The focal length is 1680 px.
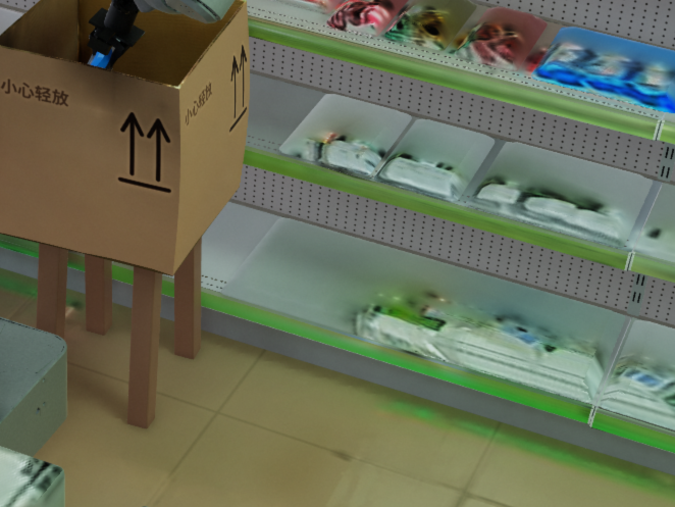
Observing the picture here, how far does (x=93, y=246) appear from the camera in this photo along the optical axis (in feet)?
11.43

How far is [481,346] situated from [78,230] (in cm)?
96.6

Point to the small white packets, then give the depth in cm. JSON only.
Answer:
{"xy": [563, 365], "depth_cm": 377.8}

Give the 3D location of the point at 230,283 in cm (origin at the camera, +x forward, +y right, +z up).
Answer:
(395.3, -25.1, -7.0)

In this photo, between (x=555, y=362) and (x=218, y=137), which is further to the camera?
(x=555, y=362)

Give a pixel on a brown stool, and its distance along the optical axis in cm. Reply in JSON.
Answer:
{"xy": [143, 354], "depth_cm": 367.1}

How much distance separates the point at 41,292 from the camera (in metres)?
3.68

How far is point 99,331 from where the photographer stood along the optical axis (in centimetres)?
403.6

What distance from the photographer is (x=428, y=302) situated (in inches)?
155.03

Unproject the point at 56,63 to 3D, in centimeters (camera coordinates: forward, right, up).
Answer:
(326.8, -54.7, 36.9)

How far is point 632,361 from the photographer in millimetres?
3815

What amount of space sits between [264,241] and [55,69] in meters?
0.97

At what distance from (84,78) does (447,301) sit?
1112 millimetres

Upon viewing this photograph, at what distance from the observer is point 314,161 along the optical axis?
373.1cm

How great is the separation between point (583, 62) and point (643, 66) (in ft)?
0.42

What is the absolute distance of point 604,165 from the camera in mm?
3785

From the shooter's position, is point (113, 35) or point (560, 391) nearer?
point (113, 35)

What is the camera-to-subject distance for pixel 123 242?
345.0 centimetres

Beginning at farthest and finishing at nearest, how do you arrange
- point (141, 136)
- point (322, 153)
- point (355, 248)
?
point (355, 248) > point (322, 153) > point (141, 136)
